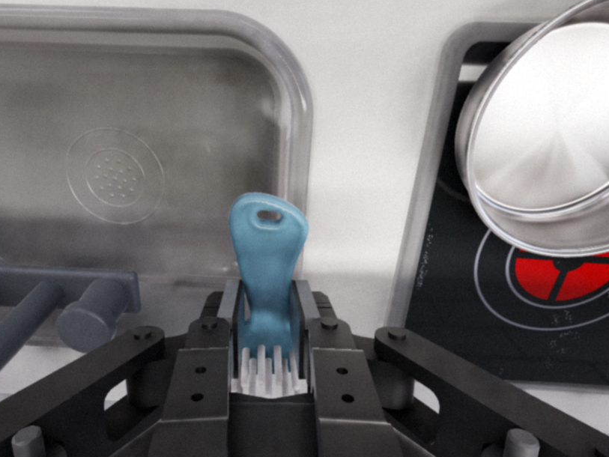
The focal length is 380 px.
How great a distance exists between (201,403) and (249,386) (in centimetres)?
9.5

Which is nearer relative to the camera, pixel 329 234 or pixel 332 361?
pixel 332 361

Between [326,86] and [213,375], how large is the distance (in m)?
0.135

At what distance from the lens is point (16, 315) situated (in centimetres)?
17.0

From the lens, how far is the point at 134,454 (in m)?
0.065

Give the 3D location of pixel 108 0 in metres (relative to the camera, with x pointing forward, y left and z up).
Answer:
(0.151, 0.083, 0.096)

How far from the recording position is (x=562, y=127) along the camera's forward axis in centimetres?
18.1

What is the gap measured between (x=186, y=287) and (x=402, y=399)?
19.4 centimetres

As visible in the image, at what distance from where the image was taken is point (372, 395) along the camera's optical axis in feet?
0.254

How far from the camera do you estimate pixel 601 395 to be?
26.1cm

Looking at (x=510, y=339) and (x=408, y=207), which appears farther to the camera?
(x=510, y=339)

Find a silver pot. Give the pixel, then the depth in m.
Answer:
[535,133], 0.182 m

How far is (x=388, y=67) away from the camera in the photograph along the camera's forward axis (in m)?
0.171

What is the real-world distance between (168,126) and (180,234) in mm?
74

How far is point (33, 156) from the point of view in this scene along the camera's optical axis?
0.741 ft

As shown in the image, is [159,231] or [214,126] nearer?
[214,126]

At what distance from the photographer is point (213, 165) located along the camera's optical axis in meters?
0.237

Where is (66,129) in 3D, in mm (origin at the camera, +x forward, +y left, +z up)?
(221, 150, 61)
